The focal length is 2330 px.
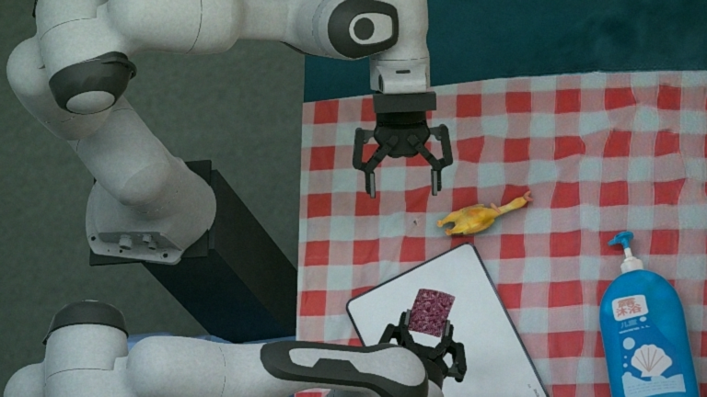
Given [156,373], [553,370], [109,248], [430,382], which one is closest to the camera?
[156,373]

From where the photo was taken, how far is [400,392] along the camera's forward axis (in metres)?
3.131

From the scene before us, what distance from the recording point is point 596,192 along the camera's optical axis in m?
3.681

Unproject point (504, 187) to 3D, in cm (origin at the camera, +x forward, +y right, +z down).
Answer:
(372.2, 24.2, -1.7)

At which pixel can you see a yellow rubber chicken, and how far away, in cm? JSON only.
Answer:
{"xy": [479, 217], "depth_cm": 367.9}

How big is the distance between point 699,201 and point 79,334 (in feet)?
3.586

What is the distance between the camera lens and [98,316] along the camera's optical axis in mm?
3050

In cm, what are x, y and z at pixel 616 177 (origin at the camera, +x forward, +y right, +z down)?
(368.3, 41.6, -3.3)

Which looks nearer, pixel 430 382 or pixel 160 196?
pixel 430 382

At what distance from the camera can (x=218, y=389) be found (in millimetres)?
3028

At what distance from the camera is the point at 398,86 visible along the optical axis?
10.965 feet

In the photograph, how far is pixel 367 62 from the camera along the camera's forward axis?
3861mm

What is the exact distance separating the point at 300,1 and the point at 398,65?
174mm

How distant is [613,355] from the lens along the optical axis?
11.546 ft

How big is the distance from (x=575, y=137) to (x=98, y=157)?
777 mm

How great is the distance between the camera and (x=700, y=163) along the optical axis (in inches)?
144.01

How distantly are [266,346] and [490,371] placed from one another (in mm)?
634

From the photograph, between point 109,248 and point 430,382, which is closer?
point 430,382

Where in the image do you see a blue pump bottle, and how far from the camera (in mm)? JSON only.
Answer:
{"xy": [650, 321], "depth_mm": 3518}
